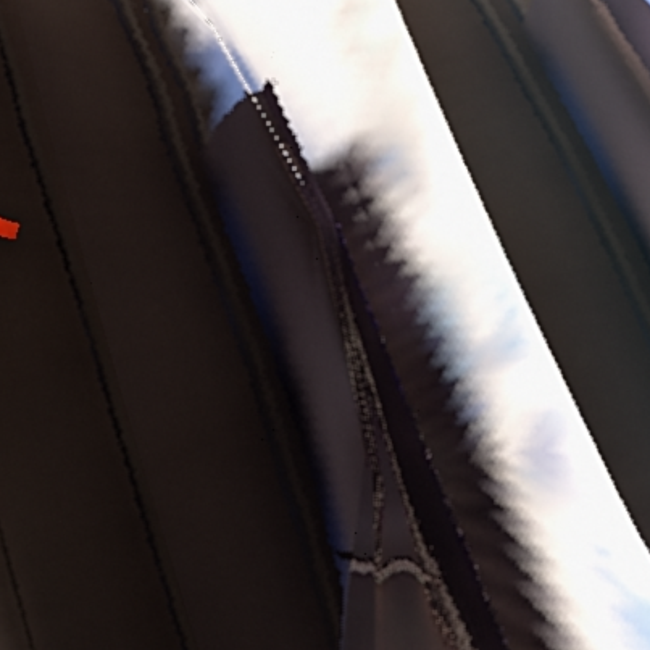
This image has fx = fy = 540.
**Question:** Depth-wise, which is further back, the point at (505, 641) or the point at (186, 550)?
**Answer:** the point at (505, 641)

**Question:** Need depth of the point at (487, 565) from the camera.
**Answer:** 0.385 metres

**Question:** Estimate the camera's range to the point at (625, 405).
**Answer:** 0.569 metres

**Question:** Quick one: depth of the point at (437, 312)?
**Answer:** 0.439 metres

